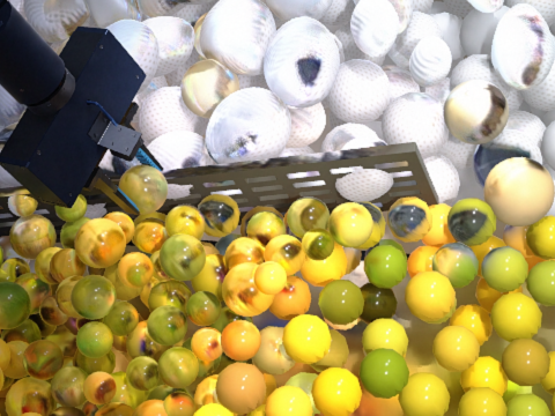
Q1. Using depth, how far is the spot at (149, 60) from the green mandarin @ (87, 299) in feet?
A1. I'd say 1 foot.

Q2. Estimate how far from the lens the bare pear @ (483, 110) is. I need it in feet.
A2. 4 feet, roughly.

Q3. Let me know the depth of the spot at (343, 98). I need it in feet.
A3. Roughly 5 feet from the viewpoint.

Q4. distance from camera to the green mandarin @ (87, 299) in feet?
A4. It's roughly 4 feet from the lens.

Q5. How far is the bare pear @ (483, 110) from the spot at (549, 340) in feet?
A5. It's about 1 foot.

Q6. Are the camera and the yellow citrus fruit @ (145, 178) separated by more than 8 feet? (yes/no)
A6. No.

